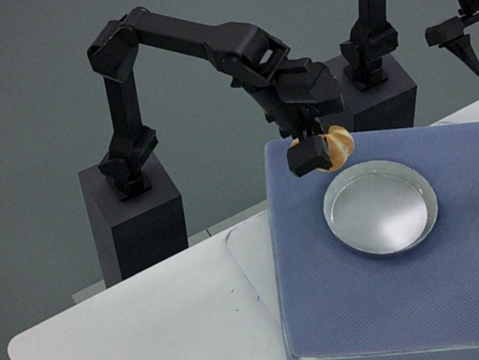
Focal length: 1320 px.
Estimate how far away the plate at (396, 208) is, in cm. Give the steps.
Actual size: about 18.1 cm
Edges: (323, 208), (437, 208)
Size in pixels = 437 - 323 = 114 px
Distance from the camera = focal length * actual size / size in pixels = 1320 * 18.1 / 114 = 209.6 cm
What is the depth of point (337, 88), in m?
1.97
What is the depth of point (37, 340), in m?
2.05
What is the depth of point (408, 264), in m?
2.05
